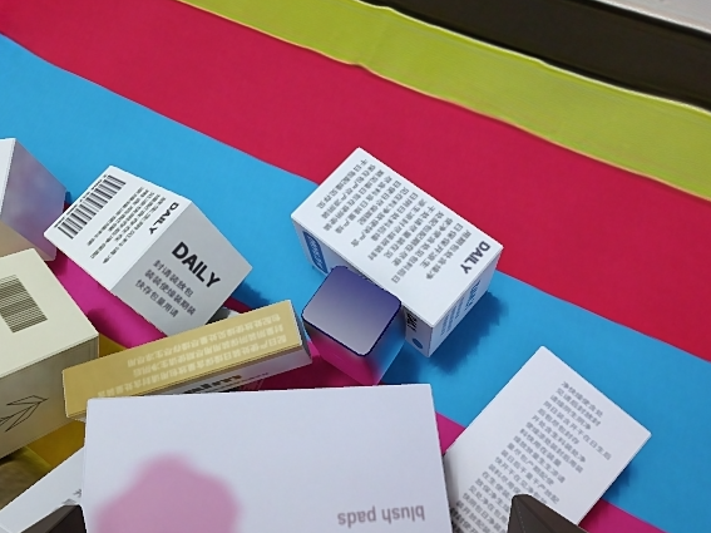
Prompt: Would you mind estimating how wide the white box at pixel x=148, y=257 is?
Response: Approx. 4.0 cm

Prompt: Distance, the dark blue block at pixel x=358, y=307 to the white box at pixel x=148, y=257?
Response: Approx. 7.1 cm

